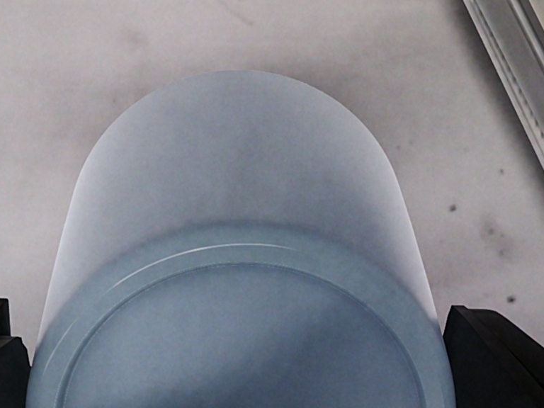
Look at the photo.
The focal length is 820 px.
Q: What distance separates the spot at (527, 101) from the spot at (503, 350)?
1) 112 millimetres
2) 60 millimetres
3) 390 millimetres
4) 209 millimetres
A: 1)
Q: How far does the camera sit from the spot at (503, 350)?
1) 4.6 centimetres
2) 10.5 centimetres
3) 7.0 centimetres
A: 2)
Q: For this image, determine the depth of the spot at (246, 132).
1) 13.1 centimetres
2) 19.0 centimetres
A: 1)
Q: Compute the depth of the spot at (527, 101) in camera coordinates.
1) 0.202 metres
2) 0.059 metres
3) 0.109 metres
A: 1)
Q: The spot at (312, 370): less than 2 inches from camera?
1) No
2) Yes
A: 1)
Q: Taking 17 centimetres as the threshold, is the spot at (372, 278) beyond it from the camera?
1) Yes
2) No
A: 2)
